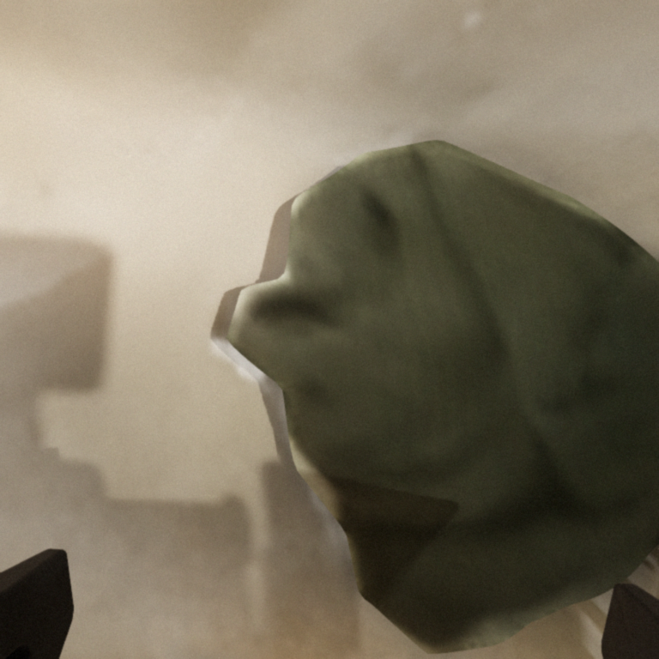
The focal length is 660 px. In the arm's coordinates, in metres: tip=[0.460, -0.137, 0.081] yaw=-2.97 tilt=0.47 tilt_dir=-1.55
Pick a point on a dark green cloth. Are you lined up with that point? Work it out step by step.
Dark green cloth: pixel (398, 335)
Where the gripper would land: (318, 503)
Error right in the picture: about 0.016 m
Error up in the picture: about 0.048 m
Picture right, in the arm's axes = (cos(yaw), sin(yaw)) = (cos(-2.97), sin(-2.97)) = (-0.985, -0.171)
Picture up, in the arm's axes = (-sin(yaw), cos(yaw)) = (0.171, -0.985)
Move = error right * picture right + error up * picture up = 0.016 * (-0.985, -0.171) + 0.048 * (0.171, -0.985) = (-0.008, -0.050) m
Target = tip + move = (0.460, -0.137) + (-0.008, -0.050) = (0.452, -0.187) m
Length of the move = sqrt((-0.008)^2 + (-0.050)^2) = 0.051 m
Lined up (within 0.02 m)? 0.051 >= 0.02, so no
